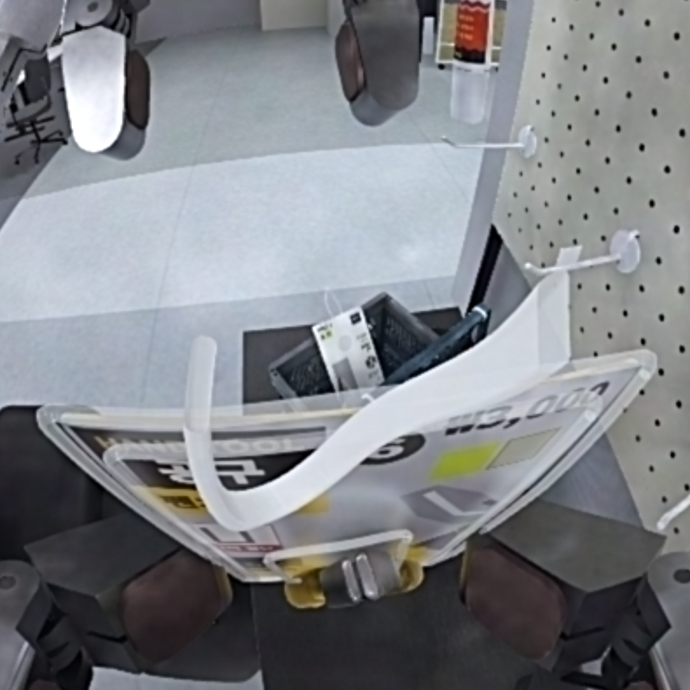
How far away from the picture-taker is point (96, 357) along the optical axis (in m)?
1.665

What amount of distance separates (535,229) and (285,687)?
0.622m

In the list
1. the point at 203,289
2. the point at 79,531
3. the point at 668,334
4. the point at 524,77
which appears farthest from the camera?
the point at 203,289

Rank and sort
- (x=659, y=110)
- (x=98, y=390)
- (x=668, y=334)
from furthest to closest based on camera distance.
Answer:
1. (x=98, y=390)
2. (x=668, y=334)
3. (x=659, y=110)

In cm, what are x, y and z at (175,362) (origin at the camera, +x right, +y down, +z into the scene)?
(-73.2, 9.6, 166.8)

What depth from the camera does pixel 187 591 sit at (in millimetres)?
87

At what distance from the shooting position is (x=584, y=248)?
12.17 inches

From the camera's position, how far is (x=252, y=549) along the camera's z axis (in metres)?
0.087

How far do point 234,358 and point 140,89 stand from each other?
1617 millimetres

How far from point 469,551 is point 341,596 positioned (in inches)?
1.92

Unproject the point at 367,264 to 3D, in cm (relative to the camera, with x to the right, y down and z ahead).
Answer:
(11.4, -40.2, 200.6)

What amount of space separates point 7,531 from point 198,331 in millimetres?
1527

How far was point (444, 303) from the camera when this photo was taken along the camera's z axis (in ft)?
6.097

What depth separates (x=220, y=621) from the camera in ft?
2.954

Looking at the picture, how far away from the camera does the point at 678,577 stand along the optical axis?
0.185 feet

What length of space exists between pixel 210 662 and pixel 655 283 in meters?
1.224

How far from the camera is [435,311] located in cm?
73.3

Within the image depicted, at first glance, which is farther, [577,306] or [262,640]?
[262,640]

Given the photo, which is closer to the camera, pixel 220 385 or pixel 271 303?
pixel 220 385

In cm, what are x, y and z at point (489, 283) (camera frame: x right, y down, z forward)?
(22.3, -8.9, 59.2)

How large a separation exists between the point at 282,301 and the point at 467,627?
161.3cm

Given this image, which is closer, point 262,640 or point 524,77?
point 524,77

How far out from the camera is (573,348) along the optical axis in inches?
13.89
